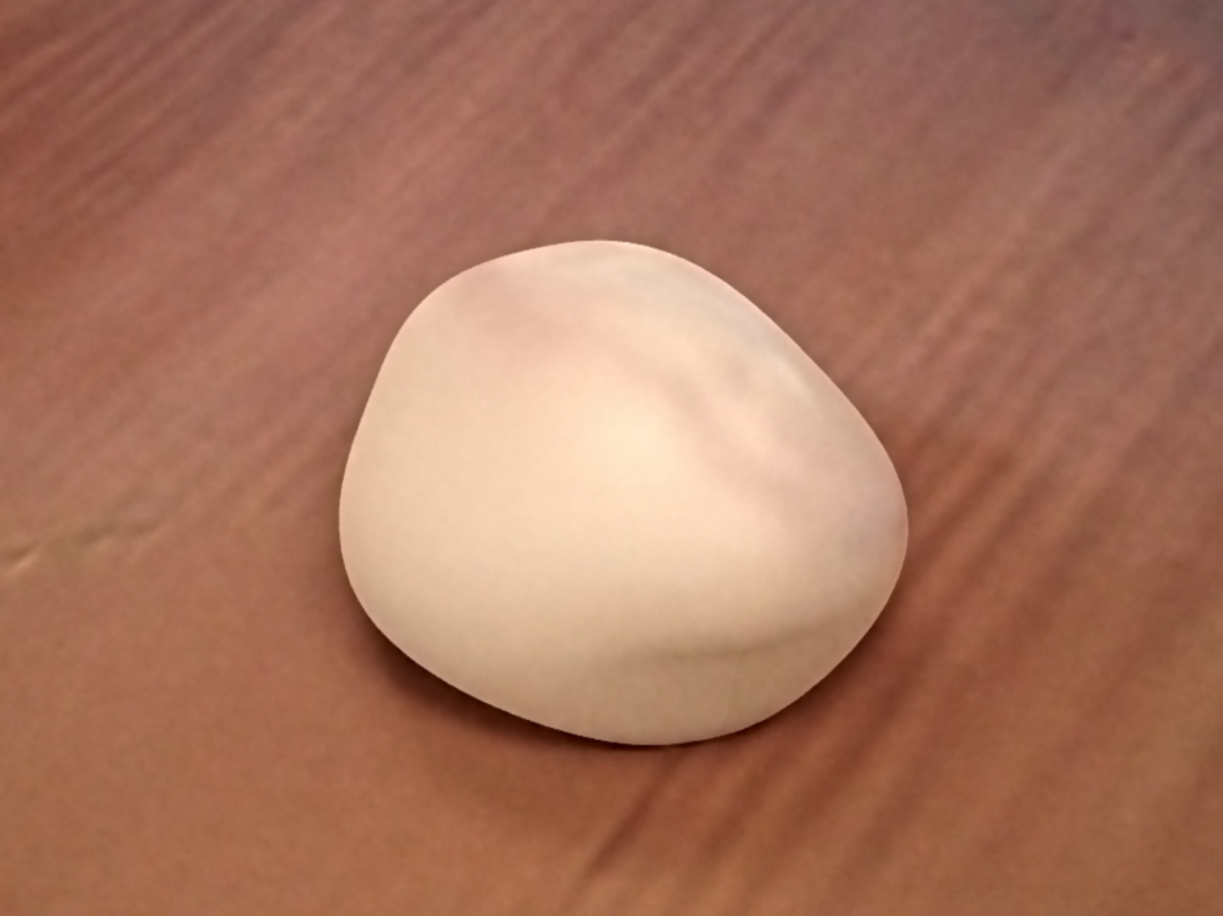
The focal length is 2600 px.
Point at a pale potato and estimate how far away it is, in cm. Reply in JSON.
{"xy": [715, 563], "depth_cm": 21.6}
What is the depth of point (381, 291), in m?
0.290
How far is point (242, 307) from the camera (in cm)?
29.0
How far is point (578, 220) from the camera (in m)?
0.296
